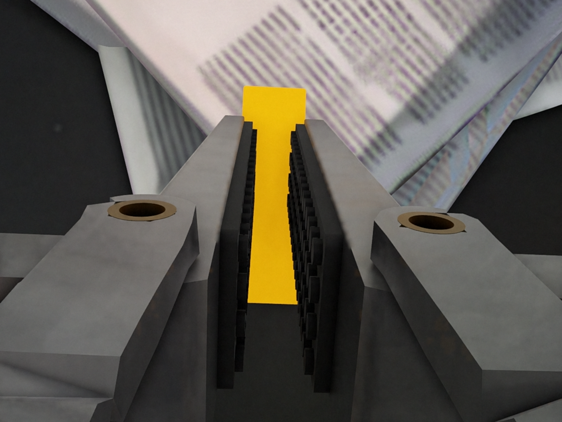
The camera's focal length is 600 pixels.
**Hey, which is nearer the camera, the point at (390, 135) or the point at (328, 242)?**
the point at (328, 242)

**Quick sanity check: the point at (2, 102) more than 8 centimeters out from the camera? (Y/N)**
Y

**Quick one: depth of the point at (148, 117)? A rough figure will do.**
18 centimeters

**Work out how far the point at (494, 7) is from the camera's viewpoint. A rough figure will do.**
17 centimeters

**How far from the camera would you say the point at (544, 73) is? A rough figure will do.**
18 centimeters

**is the point at (407, 4) further away than 40 centimeters from cam
(Y/N)**
N

**Work out how far the point at (390, 135) is from the point at (544, 73). A rough figure will do.**
5 centimeters

